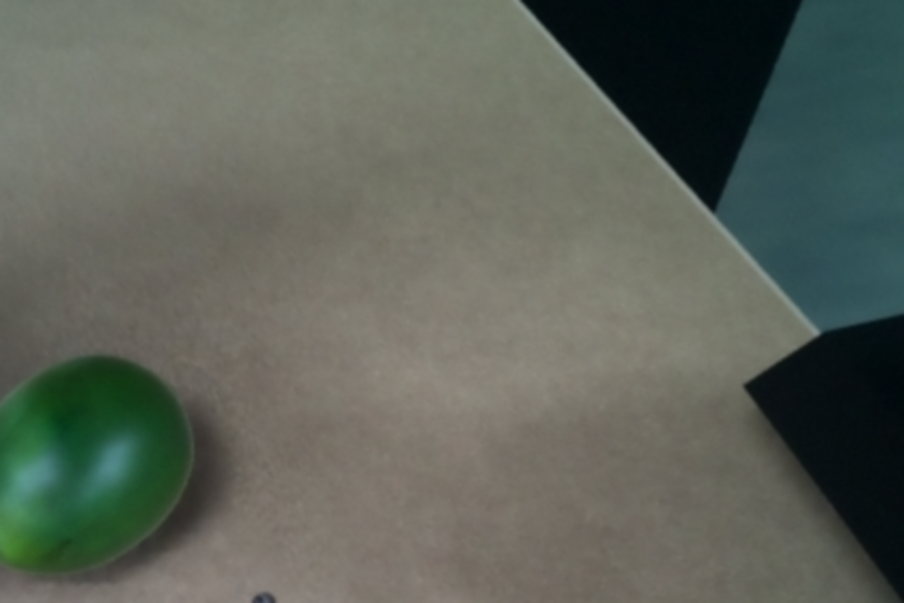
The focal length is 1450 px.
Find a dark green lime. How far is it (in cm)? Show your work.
Location: (106, 451)
Endpoints: (78, 358), (78, 572)
Size in pixels = 572 - 358 = 214 px
Real size ≈ 6.4 cm
Depth = focal length · real size / size in pixels = 1450 · 6.4 / 214 = 43.4 cm
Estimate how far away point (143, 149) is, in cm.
58.8
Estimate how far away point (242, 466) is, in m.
0.482
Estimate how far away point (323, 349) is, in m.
0.520
